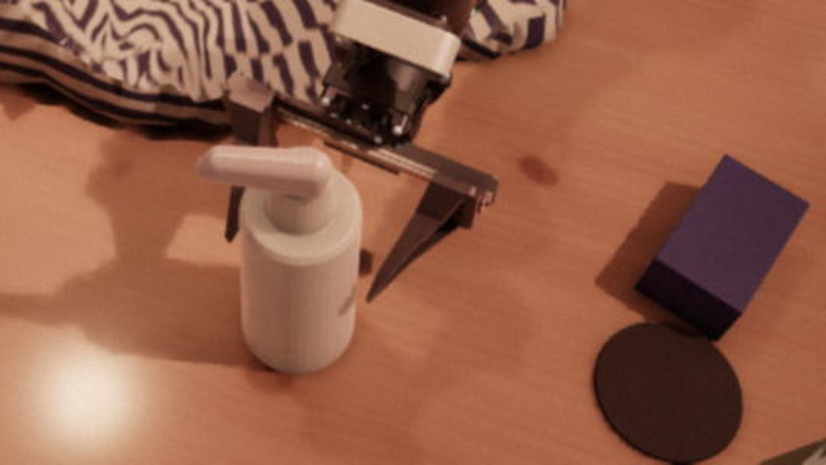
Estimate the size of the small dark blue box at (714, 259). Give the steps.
Physical size ≈ 11.1 cm
Endpoints: (677, 316), (767, 179)
Size in pixels = √((767 - 677)² + (316 - 179)²) = 164 px
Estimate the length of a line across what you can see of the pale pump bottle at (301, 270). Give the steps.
Physical size ≈ 6.5 cm
Endpoints: (240, 270), (357, 270)
Size in pixels = 357 - 240 = 117 px
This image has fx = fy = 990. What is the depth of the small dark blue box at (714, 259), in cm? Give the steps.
Depth = focal length · physical size / size in pixels = 990 · 11.1 / 164 = 67.0 cm
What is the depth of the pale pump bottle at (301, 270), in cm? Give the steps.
Depth = focal length · physical size / size in pixels = 990 · 6.5 / 117 = 55.0 cm
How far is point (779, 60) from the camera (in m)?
0.775
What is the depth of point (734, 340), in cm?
64.4
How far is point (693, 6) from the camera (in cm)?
80.1
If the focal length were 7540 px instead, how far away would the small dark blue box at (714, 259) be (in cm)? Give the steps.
Depth = focal length · physical size / size in pixels = 7540 · 11.1 / 164 = 510.3 cm
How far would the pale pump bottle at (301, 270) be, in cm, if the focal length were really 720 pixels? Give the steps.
Depth = focal length · physical size / size in pixels = 720 · 6.5 / 117 = 40.0 cm
